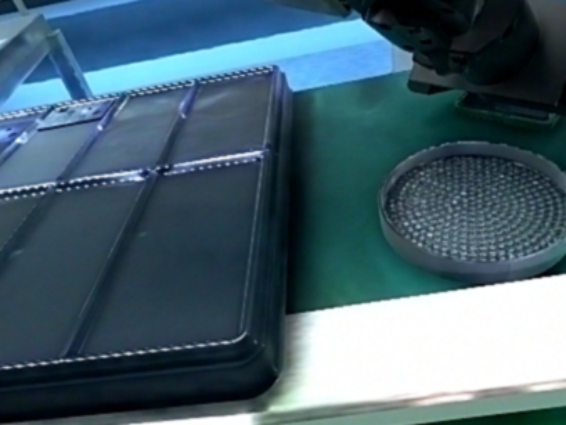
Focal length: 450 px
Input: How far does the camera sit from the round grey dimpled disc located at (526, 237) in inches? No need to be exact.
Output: It's about 10 inches away.
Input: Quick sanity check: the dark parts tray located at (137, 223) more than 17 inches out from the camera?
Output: No.
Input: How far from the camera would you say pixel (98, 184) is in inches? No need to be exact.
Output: 14 inches or so.
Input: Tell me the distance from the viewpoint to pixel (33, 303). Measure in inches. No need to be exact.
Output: Roughly 10 inches.
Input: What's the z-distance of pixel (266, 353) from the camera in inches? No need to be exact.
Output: The camera is 8 inches from pixel (266, 353).
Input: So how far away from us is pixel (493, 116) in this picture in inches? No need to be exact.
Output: Around 14 inches.
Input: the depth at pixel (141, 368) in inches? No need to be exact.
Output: Maybe 8 inches.
